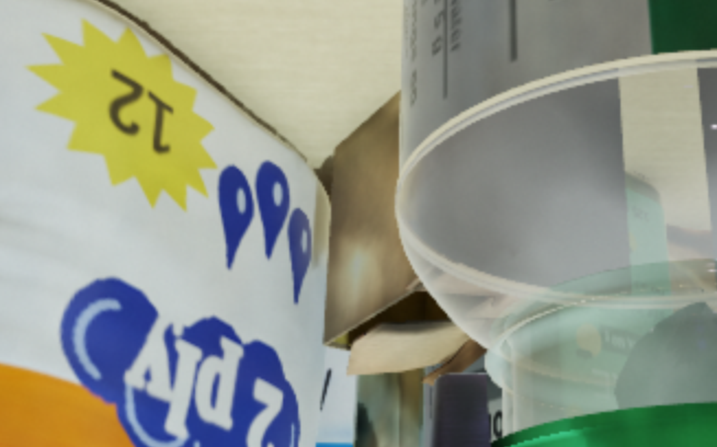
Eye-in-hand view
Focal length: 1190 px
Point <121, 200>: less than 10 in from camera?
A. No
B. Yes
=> A
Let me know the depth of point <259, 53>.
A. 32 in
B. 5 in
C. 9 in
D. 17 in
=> D
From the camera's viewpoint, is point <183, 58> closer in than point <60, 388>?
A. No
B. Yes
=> A
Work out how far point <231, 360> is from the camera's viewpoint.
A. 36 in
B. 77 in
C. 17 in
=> C
